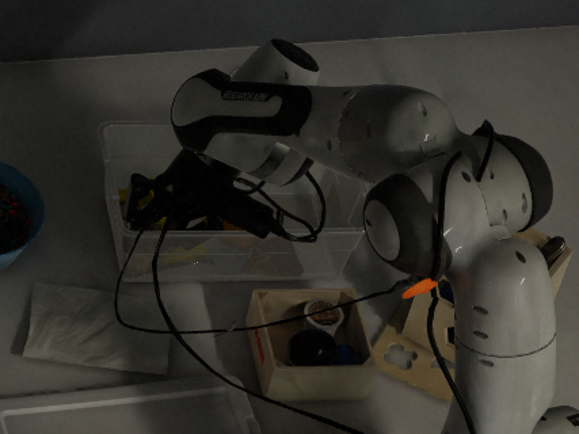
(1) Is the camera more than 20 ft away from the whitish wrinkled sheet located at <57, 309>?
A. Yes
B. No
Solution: B. No
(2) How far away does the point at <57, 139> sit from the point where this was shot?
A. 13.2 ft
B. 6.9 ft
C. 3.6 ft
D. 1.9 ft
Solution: A. 13.2 ft
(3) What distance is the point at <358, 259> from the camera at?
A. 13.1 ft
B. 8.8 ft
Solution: A. 13.1 ft
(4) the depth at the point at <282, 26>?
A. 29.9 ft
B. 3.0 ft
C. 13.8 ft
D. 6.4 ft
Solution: C. 13.8 ft
